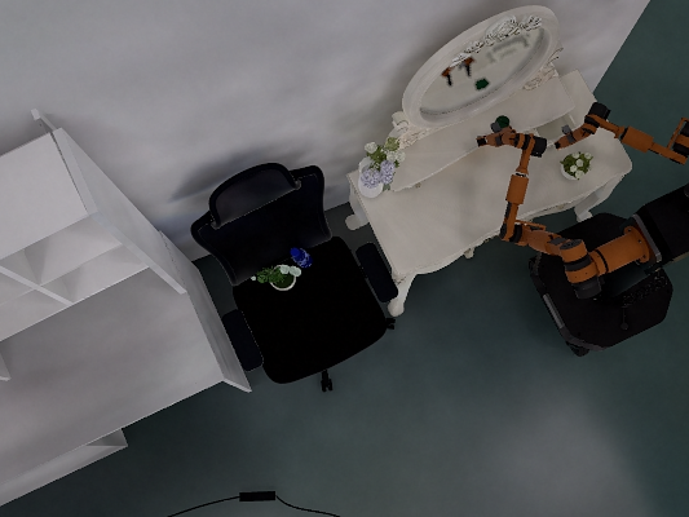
Guess how far the white vase at pixel (381,167) is from the lens.
About 3.03m from the camera.

How far is the black office chair at pixel (330,292) from where the picture was taken?
3.60m or so.

camera to point (605,10) longer than camera to point (261,300)?
No.

